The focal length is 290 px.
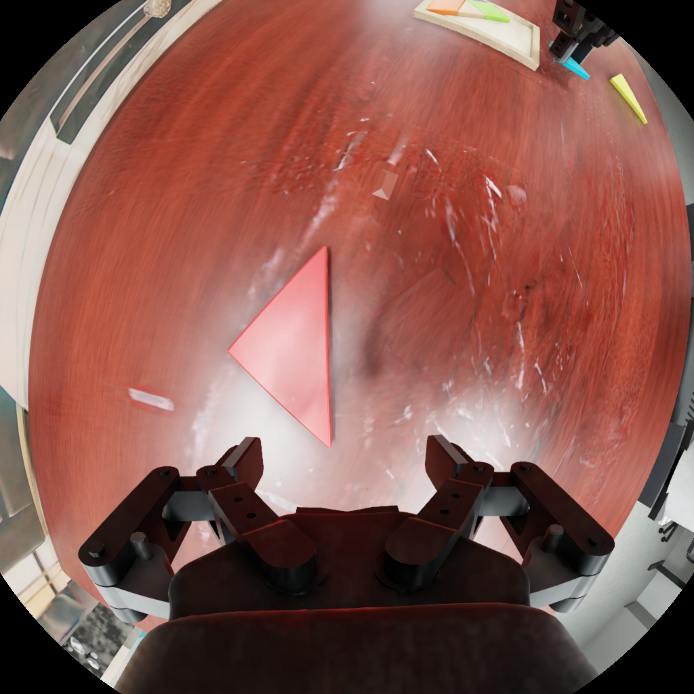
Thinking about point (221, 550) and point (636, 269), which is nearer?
point (221, 550)

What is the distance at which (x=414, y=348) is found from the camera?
0.188 m

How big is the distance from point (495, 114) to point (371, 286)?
0.214 meters

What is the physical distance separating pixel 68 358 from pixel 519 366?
40.6 centimetres

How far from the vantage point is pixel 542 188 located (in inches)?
7.12

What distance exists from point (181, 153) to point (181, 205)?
56 millimetres

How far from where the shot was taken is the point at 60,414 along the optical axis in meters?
0.188

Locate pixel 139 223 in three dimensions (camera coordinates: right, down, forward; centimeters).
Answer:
(-17.3, -10.3, 17.9)

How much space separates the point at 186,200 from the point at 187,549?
314 millimetres

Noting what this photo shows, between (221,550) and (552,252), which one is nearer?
(221,550)

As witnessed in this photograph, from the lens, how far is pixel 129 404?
188 mm

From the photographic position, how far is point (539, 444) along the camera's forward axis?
19.4 centimetres

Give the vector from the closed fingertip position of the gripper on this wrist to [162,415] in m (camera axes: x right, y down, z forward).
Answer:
(-0.145, 0.000, 0.045)

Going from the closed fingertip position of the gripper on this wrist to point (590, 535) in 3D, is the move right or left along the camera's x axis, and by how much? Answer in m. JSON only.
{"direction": "right", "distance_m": 0.063}

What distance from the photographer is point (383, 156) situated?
17.9 centimetres

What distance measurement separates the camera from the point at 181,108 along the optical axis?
17.2cm

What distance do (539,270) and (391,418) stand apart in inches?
6.48

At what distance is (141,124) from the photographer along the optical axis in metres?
0.172

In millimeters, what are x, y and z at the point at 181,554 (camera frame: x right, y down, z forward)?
(-165, 206, 197)

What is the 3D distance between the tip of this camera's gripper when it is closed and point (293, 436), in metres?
0.060

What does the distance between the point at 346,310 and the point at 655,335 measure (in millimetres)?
356

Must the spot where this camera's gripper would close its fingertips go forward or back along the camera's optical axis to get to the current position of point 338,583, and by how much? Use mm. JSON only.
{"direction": "back", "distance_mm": 97}

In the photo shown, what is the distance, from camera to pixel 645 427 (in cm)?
19.6

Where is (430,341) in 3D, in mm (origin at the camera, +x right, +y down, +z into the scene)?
(57, -3, 188)
